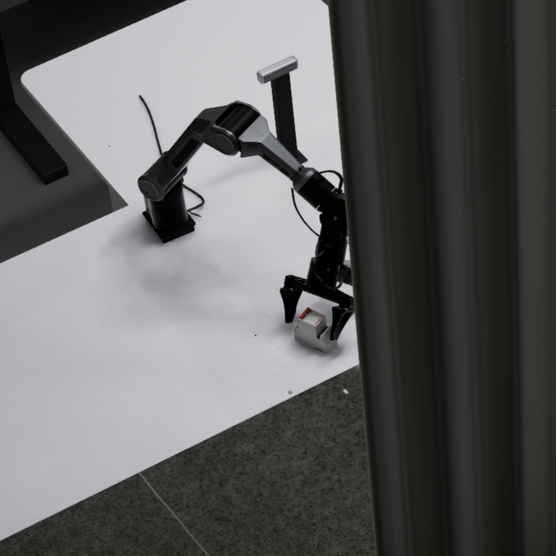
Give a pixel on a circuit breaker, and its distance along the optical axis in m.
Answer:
[318, 337], 4.496 m

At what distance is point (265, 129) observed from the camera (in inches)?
175.57

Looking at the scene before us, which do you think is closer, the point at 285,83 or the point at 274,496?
the point at 274,496

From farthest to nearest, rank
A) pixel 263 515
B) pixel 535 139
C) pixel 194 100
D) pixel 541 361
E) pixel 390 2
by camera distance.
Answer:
pixel 194 100 > pixel 263 515 > pixel 541 361 > pixel 535 139 > pixel 390 2

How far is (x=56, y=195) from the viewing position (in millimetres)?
5998

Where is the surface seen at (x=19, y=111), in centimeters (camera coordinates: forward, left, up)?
(619.1, 68.3, 43.9)

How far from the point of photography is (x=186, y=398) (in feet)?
14.64

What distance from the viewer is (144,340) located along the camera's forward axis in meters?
4.58

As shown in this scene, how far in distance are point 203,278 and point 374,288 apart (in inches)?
59.16

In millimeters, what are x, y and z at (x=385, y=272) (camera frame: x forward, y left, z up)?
(3194, -146, 7)

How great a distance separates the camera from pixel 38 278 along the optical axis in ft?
15.52

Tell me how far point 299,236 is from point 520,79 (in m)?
1.65

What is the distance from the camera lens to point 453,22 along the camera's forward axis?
9.743 feet

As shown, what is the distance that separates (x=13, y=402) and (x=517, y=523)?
3.834 feet

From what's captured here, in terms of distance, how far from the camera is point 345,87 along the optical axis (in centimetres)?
296.5

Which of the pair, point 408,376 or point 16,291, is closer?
point 408,376

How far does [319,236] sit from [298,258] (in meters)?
0.24

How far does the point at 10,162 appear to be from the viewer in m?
6.10
